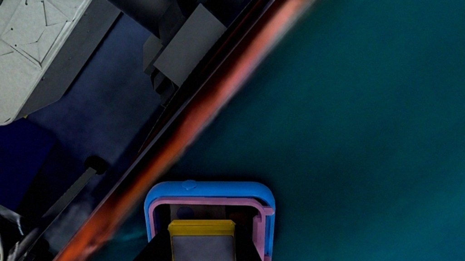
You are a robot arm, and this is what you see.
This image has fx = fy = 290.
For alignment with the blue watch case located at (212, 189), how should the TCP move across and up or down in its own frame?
Move the gripper 3 mm right and 15 mm up.
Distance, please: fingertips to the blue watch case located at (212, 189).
Distance is 17 mm.
